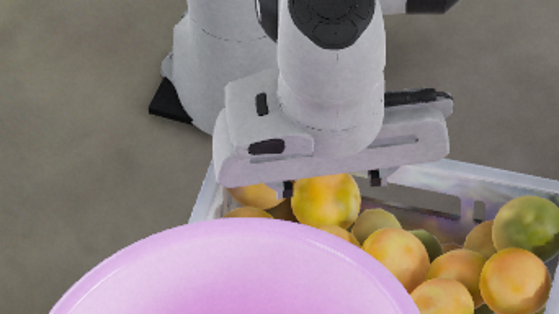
viewer distance to pixel [465, 64]: 3.41m
camera range to pixel [154, 23]: 3.46m
pixel [257, 233]/pixel [134, 64] farther from lens: pixel [134, 64]
estimated depth of pixel [543, 275]: 2.89m
